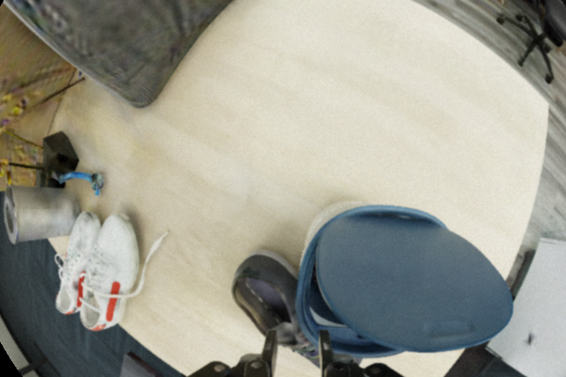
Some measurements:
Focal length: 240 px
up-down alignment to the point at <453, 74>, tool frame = up 29.1cm
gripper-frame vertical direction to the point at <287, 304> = down
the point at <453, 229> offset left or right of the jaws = right 22.2cm
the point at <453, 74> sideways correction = right 24.9cm
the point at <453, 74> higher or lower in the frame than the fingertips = higher
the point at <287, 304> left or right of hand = left
